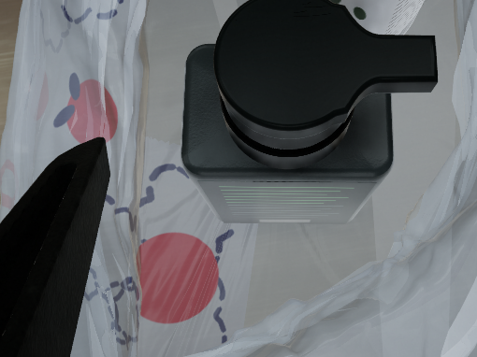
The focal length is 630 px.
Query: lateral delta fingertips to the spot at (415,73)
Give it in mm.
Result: Right by 25 mm.
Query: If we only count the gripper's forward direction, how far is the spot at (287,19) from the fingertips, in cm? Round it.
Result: Approximately 3 cm.
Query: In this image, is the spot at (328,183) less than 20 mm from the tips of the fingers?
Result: No.
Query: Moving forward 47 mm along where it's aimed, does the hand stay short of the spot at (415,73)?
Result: No.
